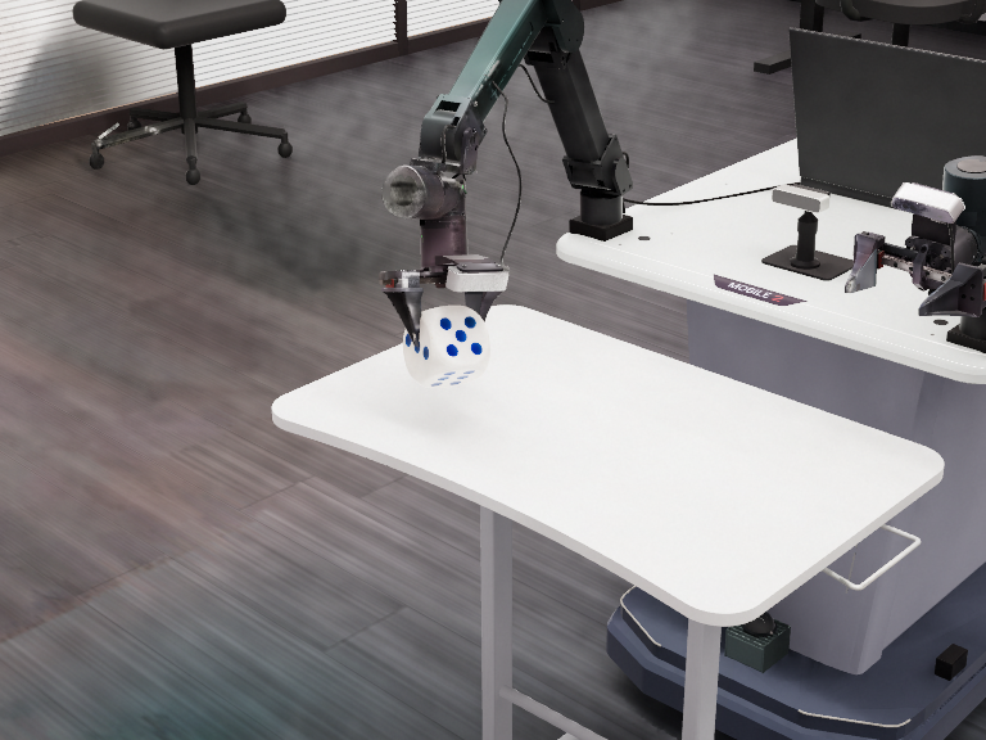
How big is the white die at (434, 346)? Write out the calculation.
Actual size ≈ 10.9 cm
Edge pixels: (403, 346), (490, 346)
Size in pixels = 490 - 403 = 87 px
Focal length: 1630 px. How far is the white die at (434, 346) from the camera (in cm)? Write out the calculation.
Depth = focal length × actual size / size in pixels = 1630 × 10.9 / 87 = 204.2 cm
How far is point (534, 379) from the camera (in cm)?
211.1
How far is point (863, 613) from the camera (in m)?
2.354
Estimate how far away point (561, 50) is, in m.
2.095
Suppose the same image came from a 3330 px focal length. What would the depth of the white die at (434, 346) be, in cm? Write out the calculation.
Depth = focal length × actual size / size in pixels = 3330 × 10.9 / 87 = 417.2 cm
